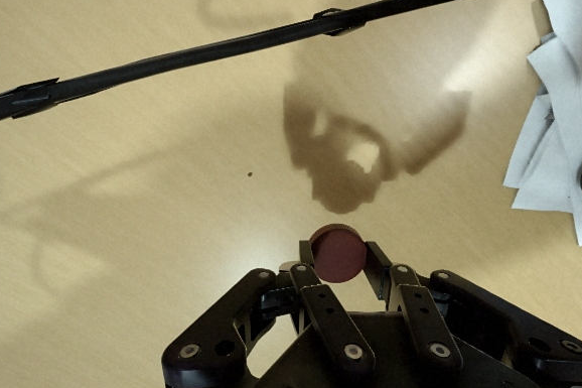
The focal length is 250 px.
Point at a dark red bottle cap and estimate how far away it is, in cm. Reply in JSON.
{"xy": [334, 241], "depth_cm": 16.2}
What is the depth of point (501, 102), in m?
0.201
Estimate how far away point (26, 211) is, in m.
0.213
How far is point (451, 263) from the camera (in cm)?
24.0
